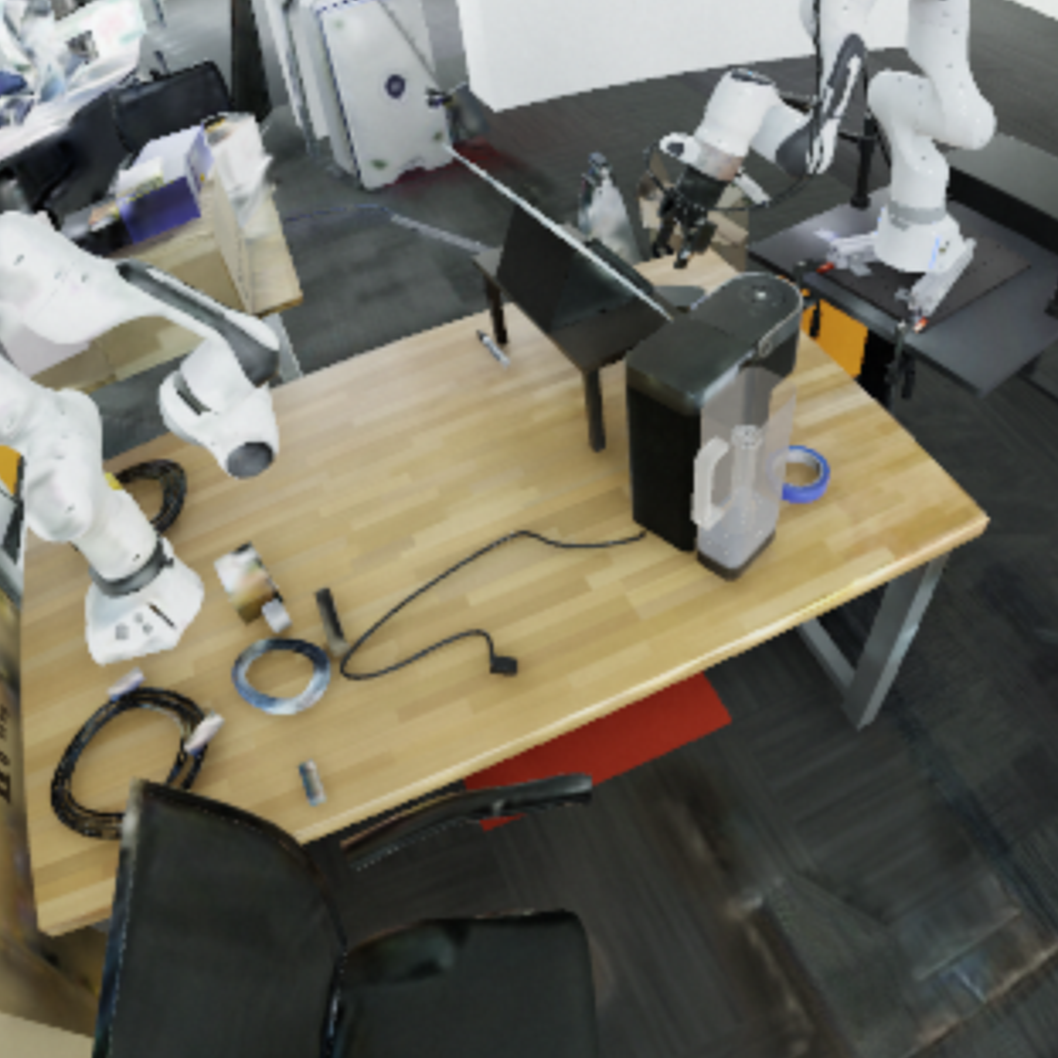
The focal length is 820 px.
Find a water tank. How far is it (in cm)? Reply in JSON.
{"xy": [722, 481], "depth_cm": 102.4}
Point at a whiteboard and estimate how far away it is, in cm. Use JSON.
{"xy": [532, 260], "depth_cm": 124.8}
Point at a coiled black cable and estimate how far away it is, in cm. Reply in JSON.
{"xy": [202, 739], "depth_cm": 103.9}
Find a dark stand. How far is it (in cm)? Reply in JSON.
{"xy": [637, 324], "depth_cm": 124.3}
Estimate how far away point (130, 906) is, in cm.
72.9
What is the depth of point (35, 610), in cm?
122.8
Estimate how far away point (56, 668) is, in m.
1.15
